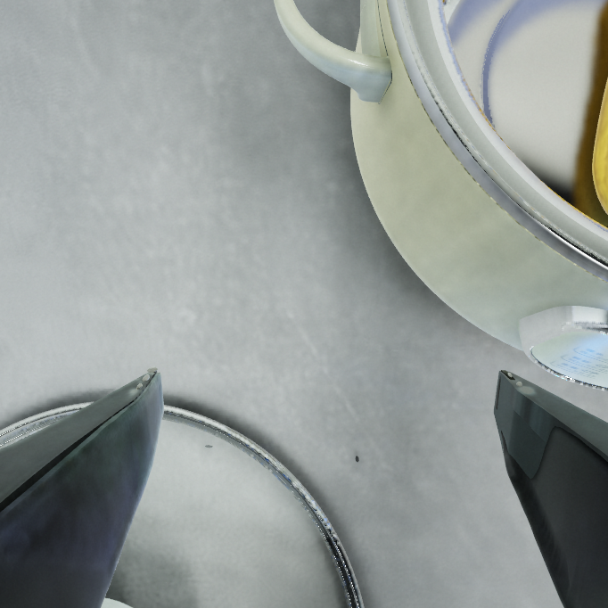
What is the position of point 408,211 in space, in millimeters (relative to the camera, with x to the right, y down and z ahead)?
(40, -35, 235)

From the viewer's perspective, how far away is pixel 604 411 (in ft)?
0.965

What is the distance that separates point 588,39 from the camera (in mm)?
273

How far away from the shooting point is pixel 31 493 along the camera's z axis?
0.276ft

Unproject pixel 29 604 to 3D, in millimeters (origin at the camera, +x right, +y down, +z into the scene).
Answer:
(-38, 42, 84)

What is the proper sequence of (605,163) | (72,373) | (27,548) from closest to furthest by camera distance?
1. (27,548)
2. (605,163)
3. (72,373)

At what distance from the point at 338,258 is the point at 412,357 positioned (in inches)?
2.43

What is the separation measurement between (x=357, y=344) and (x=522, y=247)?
0.431ft

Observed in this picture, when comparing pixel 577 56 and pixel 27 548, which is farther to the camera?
pixel 577 56

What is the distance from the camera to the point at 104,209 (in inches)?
12.64

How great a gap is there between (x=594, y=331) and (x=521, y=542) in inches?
5.52

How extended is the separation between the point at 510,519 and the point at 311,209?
0.586 ft

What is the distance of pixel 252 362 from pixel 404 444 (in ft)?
0.275

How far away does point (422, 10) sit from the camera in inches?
7.63

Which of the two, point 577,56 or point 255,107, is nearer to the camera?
point 577,56

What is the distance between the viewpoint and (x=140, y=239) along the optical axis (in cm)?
31.8

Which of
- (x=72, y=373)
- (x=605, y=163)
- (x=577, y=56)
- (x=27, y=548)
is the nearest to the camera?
(x=27, y=548)

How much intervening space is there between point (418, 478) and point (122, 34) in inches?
11.02

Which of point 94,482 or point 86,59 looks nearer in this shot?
point 94,482

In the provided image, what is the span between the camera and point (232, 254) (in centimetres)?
31.4

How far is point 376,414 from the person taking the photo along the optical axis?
298 millimetres

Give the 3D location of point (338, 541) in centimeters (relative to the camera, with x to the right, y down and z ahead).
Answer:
(1.6, 10.8, 27.7)

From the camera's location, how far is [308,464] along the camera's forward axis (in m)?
0.295
